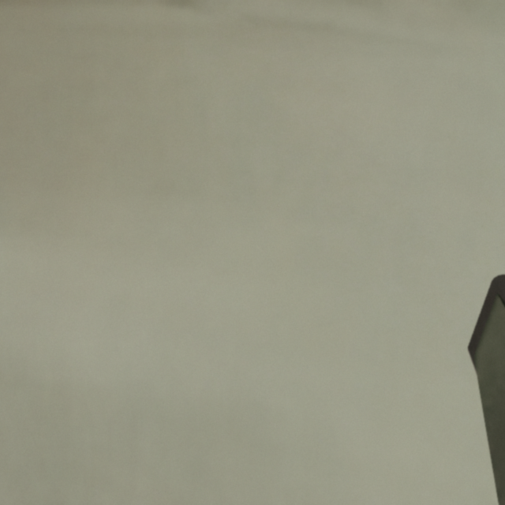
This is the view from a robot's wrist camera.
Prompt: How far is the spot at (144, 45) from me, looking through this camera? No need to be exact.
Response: 35 cm

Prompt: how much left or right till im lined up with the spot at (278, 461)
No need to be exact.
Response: 3 cm to the right

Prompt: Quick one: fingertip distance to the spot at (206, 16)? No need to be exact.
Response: 27 cm

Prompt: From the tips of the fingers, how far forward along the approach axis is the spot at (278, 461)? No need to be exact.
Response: 10 cm

